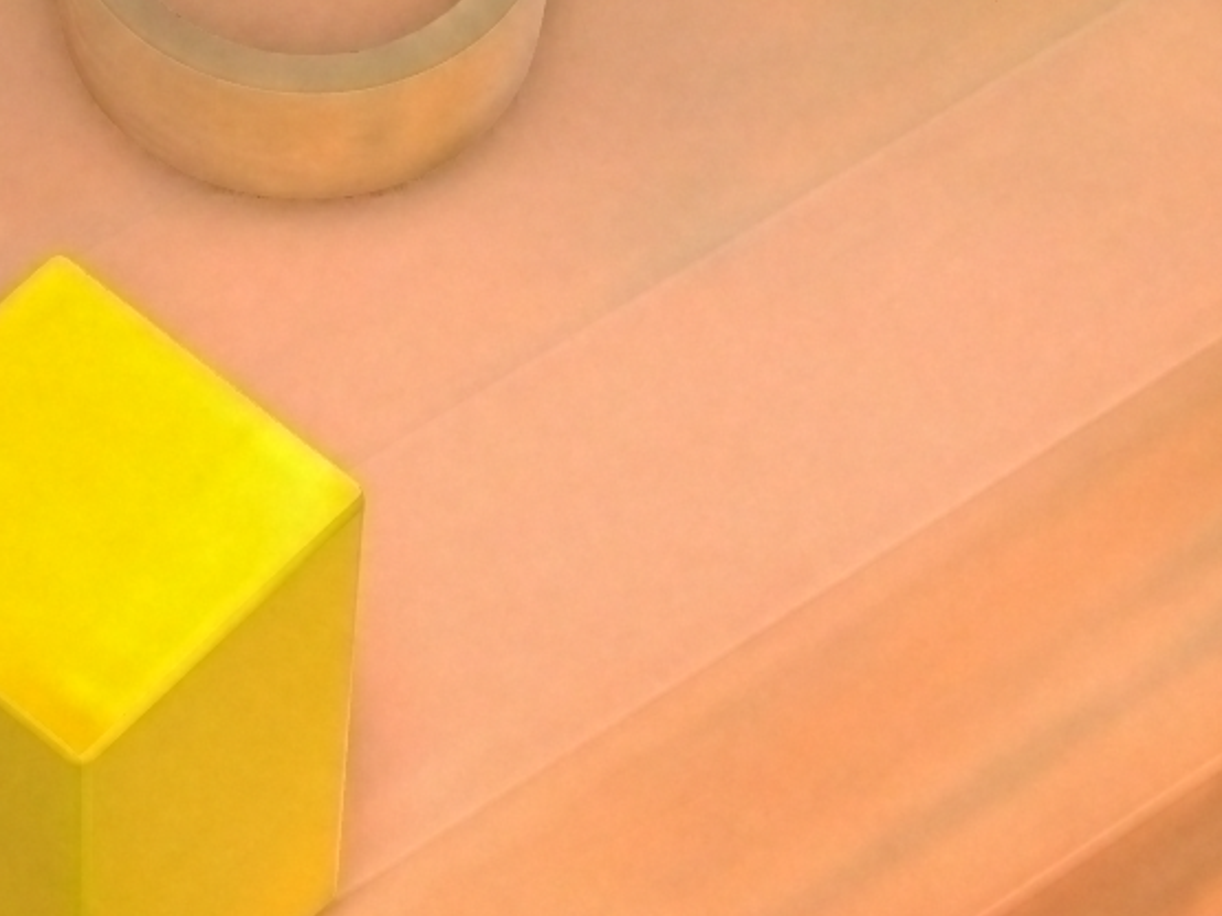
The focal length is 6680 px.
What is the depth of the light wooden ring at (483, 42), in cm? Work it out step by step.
Physical span ≈ 3.8 cm
Edge pixels: (68, 53), (532, 53)
Span in pixels = 532 - 68 = 464 px
Depth = focal length × physical span / span in pixels = 6680 × 3.8 / 464 = 54.7 cm
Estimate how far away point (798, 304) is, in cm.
54.1
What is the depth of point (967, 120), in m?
0.552
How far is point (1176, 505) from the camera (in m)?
0.534
